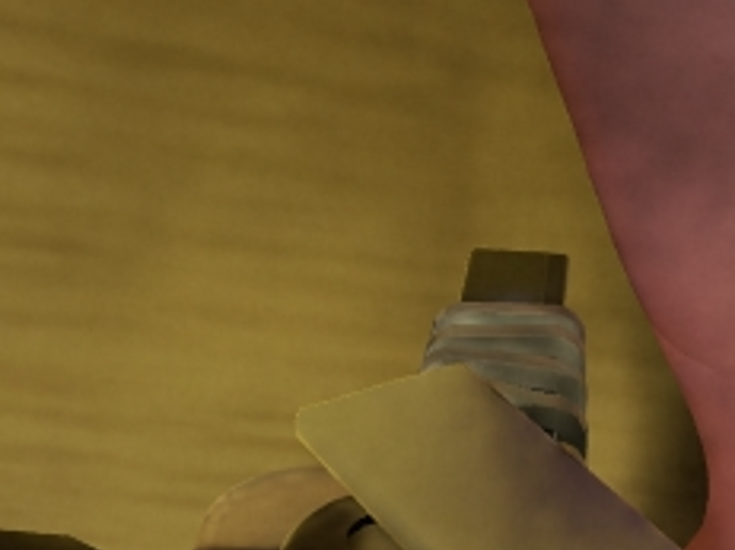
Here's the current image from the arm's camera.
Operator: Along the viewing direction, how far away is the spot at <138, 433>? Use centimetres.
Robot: 18.9 centimetres
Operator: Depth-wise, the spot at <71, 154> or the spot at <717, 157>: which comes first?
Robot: the spot at <717, 157>
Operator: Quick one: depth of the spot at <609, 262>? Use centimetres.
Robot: 18.0 centimetres
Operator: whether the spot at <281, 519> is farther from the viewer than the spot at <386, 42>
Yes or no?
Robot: no
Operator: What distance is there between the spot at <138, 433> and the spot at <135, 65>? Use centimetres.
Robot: 3.1 centimetres
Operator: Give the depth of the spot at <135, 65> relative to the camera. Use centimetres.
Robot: 17.7 centimetres
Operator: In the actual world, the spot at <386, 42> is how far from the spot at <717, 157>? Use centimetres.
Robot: 4.2 centimetres
